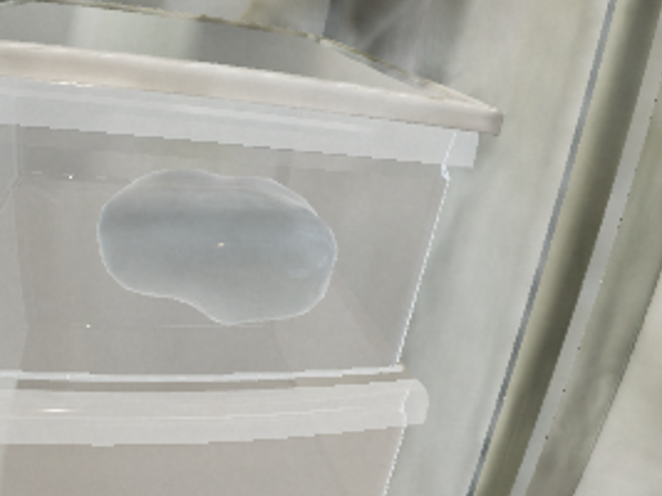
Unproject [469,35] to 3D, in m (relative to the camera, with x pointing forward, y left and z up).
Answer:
(0.446, -0.105, 0.167)

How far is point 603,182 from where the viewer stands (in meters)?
0.349

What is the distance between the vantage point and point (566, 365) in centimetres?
49.8

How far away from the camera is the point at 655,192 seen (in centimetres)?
26.1

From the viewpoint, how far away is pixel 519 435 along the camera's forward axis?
0.424m

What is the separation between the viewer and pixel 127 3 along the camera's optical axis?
2.375 ft

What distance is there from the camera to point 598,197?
0.352 metres

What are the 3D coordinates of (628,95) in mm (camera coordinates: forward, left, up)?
(327, -179, 93)

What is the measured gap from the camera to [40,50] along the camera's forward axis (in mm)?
289

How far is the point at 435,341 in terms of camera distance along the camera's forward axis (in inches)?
19.29
